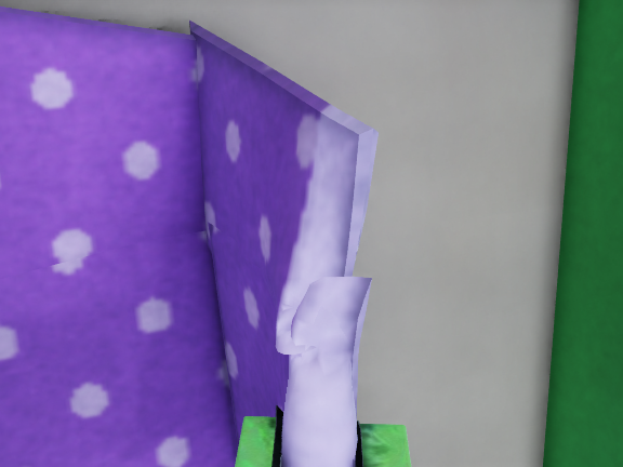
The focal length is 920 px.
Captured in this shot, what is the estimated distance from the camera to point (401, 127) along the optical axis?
264mm

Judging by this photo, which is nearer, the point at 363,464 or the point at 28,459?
the point at 363,464

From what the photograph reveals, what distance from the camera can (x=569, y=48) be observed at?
29.1cm

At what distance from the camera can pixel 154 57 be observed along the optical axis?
0.206 metres

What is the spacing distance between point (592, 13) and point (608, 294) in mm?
86

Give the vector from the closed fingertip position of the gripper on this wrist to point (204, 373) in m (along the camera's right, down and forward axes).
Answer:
(-0.027, -0.008, 0.061)

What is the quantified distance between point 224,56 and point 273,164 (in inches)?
1.30

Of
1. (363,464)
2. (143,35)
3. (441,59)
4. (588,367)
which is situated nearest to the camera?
(363,464)

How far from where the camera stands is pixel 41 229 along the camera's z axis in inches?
8.07

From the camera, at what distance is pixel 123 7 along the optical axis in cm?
21.8

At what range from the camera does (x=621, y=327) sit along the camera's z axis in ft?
0.927

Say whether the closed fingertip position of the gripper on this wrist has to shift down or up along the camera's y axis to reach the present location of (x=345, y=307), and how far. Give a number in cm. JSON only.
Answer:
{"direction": "up", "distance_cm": 3.0}

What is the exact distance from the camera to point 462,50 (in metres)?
0.270

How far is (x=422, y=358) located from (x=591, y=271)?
60 millimetres

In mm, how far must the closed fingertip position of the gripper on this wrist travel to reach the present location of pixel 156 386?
70

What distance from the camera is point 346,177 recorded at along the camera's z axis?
15.3cm

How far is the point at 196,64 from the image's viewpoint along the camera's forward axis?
210 millimetres

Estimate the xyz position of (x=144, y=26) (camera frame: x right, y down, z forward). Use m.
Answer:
(-0.041, -0.050, 0.222)

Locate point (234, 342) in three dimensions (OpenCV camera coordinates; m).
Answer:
(-0.018, 0.025, 0.213)

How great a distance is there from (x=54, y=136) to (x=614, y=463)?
19.7 centimetres

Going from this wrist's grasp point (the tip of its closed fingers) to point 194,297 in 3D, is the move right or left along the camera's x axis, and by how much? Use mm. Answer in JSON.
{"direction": "left", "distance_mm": 29}

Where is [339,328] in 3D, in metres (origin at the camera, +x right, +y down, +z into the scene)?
(0.005, 0.016, 0.154)

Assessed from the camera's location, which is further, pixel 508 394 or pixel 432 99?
pixel 508 394

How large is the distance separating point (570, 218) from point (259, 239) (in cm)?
14.7

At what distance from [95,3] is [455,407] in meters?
0.166

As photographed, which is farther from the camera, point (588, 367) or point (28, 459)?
point (588, 367)

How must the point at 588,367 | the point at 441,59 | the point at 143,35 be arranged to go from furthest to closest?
the point at 588,367
the point at 441,59
the point at 143,35
